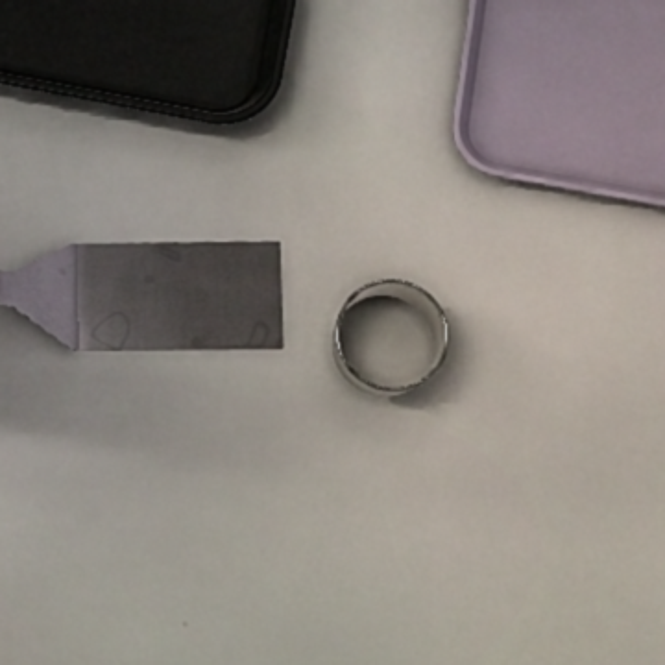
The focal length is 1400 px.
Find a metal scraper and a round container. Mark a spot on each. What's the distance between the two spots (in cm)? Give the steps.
Metal scraper: pixel (113, 294), depth ≈ 87.9 cm
Round container: pixel (392, 285), depth ≈ 86.2 cm
Gap across the image ≈ 17.3 cm
Depth gap = 87.9 − 86.2 = 1.7 cm
Total distance = √(gap across the image² + depth gap²) = √(17.3² + 1.7²) = 17.4 cm
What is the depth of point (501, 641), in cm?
85.5
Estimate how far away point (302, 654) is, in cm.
84.6
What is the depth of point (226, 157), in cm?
90.1
